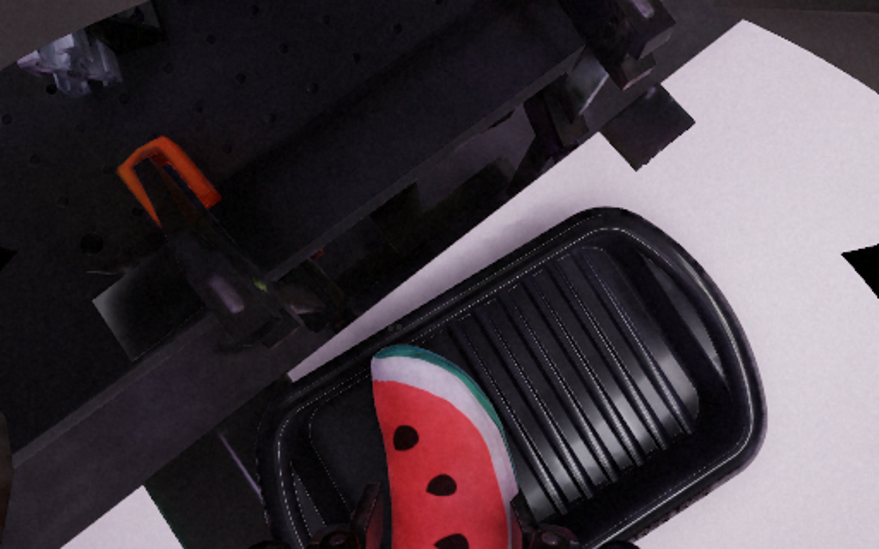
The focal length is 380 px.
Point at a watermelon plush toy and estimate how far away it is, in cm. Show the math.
Pixel: (469, 467)
Opposite edges: (386, 454), (506, 440)
Size in pixels = sqrt((506 - 386)^2 + (454 - 440)^2) = 121 px
Real size: about 4.8 cm
Depth = focal length * real size / size in pixels = 380 * 4.8 / 121 = 15.1 cm
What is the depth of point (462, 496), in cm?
13.9
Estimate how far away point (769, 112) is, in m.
0.23
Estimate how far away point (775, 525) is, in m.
0.21
